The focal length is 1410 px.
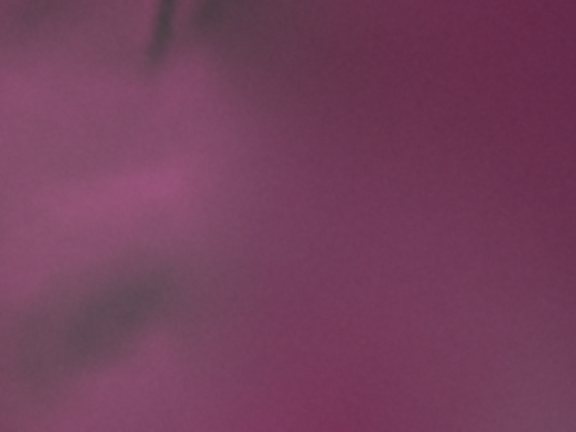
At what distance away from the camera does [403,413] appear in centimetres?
19.7

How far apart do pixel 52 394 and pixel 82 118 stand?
0.045 metres

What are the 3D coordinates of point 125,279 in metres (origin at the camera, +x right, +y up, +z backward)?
(-0.025, -0.010, -0.215)

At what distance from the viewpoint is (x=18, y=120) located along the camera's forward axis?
22.3 centimetres

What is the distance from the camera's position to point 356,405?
0.655 ft

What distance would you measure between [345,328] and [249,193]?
0.091ft

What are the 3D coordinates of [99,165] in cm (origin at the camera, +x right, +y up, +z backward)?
(-3.0, 0.8, -22.1)

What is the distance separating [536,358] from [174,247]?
0.058 meters

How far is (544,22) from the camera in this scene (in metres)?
0.223

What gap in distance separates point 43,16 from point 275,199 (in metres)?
0.050

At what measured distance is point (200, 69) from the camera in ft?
0.745

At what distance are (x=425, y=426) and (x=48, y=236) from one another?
0.215 ft

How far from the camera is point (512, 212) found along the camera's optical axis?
0.207 m

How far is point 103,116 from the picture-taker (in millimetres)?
224

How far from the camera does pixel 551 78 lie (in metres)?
0.217

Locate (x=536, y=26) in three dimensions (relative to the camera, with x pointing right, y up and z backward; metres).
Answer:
(0.039, 0.030, -0.223)

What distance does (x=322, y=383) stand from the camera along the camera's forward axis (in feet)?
0.666
